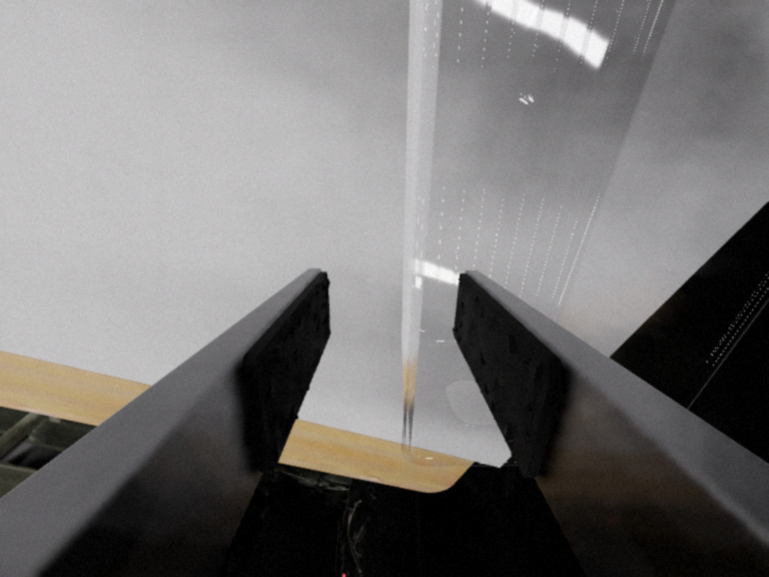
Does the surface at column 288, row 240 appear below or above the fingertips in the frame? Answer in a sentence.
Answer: The surface at column 288, row 240 appears above the fingertips in the frame.
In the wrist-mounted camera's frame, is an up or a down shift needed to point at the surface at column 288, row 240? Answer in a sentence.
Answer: Per the wrist feed, pointing the jaws at the surface at column 288, row 240 needs a move up.
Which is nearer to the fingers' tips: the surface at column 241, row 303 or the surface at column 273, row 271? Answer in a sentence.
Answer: Checking the surface at column 241, row 303 against the surface at column 273, row 271, the one nearer my gripper is the surface at column 273, row 271.
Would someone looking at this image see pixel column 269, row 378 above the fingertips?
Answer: No.
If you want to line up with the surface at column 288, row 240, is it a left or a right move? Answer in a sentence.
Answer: To center on the surface at column 288, row 240, the arm must translate left.
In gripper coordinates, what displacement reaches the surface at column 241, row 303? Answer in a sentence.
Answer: The TCP reaches the surface at column 241, row 303 after a tool-frame translation of 8.7 cm left, 2.5 cm down and 6.9 cm forward.
